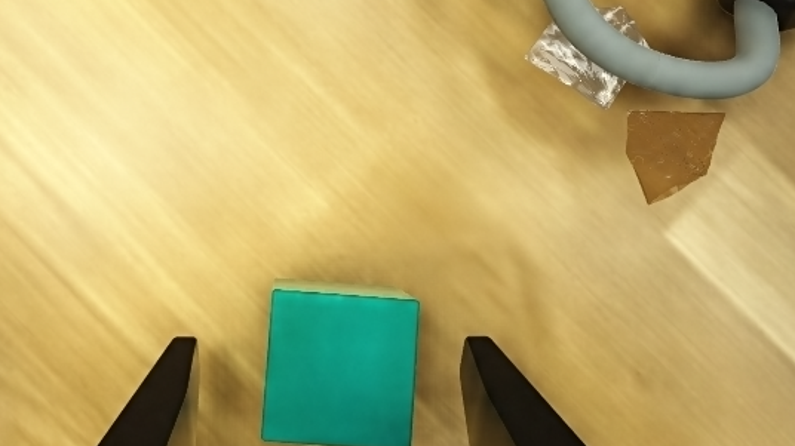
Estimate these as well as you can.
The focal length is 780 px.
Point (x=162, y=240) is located 4.2cm from the end effector's fingertips.
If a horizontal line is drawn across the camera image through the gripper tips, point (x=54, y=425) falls below it.
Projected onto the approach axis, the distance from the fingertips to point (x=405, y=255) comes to 2.3cm.
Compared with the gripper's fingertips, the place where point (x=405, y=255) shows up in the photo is higher.
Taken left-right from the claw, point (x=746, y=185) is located 8.7cm right.
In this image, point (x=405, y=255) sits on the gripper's right.
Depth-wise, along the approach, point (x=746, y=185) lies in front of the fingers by 3.2cm.
